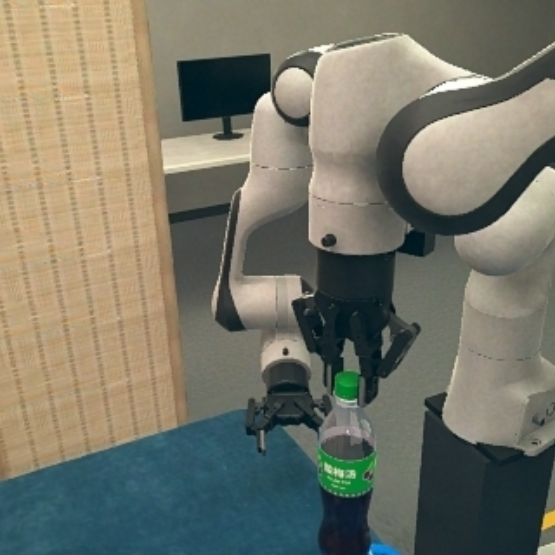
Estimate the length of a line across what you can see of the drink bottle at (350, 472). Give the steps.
Real size: about 6.0 cm
Edges: (317, 472), (374, 472)
Apparent size = 374 - 317 = 57 px
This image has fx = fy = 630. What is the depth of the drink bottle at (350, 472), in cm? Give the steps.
Distance from the camera = focal length * real size / apparent size = 630 * 6.0 / 57 = 66.3 cm
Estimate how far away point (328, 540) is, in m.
0.709
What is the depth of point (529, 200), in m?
0.770
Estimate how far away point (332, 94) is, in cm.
51.1
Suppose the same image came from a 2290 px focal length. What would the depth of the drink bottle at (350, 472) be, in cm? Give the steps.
Distance from the camera = focal length * real size / apparent size = 2290 * 6.0 / 57 = 241.1 cm
